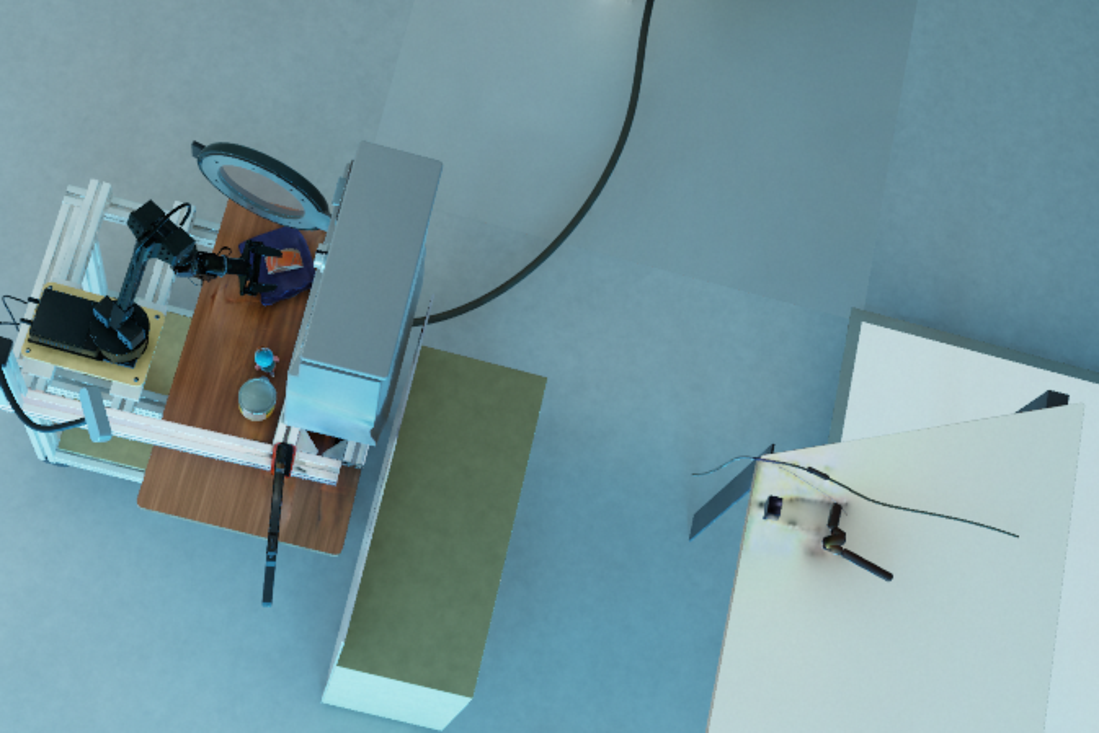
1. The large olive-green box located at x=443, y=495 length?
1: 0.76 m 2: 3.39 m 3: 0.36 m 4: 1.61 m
1
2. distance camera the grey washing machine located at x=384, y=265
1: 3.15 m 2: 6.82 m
1
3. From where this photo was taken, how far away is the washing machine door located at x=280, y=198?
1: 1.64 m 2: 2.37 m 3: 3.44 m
3
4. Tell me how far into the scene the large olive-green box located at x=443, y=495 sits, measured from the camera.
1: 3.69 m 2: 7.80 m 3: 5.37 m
1
